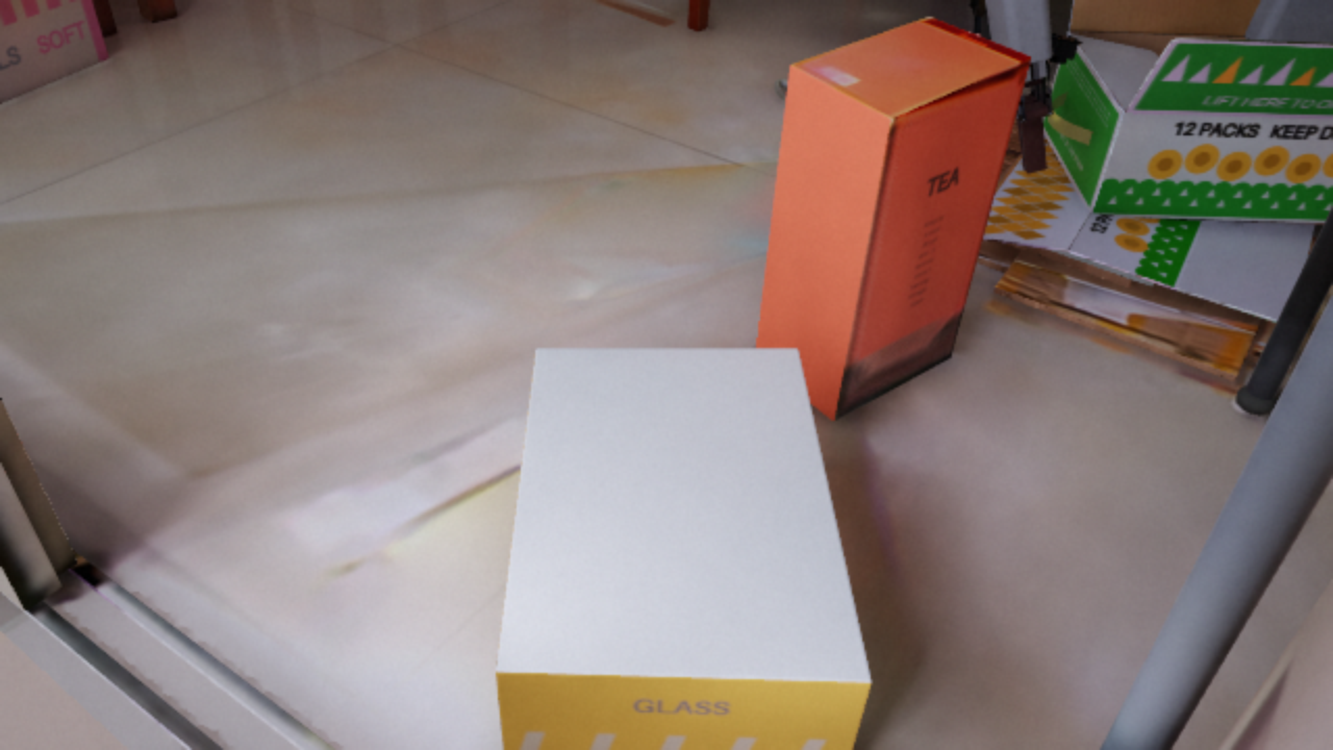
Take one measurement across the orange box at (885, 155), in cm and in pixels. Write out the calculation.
Actual size ≈ 33.7 cm
Edges: (818, 408), (922, 19)
Size in pixels = √((922 - 818)² + (408 - 19)²) = 403 px
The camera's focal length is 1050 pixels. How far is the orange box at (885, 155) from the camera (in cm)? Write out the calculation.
Distance = focal length × actual size / size in pixels = 1050 × 33.7 / 403 = 87.8 cm
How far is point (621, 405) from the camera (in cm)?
75.3
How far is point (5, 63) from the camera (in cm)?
133.1
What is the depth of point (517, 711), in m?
0.598
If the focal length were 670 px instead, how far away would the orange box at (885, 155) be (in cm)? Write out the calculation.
Distance = focal length × actual size / size in pixels = 670 × 33.7 / 403 = 56.0 cm
